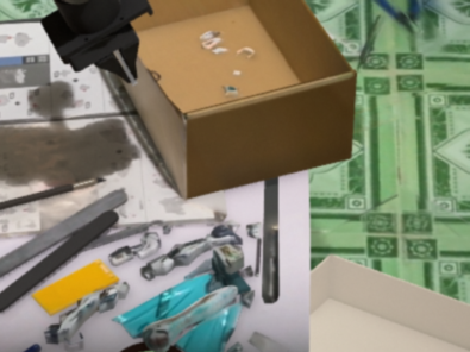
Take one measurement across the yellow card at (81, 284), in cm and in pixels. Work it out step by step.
Actual size ≈ 8.5 cm
Endpoints: (40, 306), (110, 269)
Apparent size = sqrt((110 - 40)^2 + (306 - 269)^2) = 79 px
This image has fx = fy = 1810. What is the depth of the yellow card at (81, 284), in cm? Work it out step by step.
Depth = focal length * actual size / apparent size = 1810 * 8.5 / 79 = 194.7 cm
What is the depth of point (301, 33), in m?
2.011
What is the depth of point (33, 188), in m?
1.966
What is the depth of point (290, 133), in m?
1.920
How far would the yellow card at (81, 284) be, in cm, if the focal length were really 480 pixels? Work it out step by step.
Depth = focal length * actual size / apparent size = 480 * 8.5 / 79 = 51.6 cm
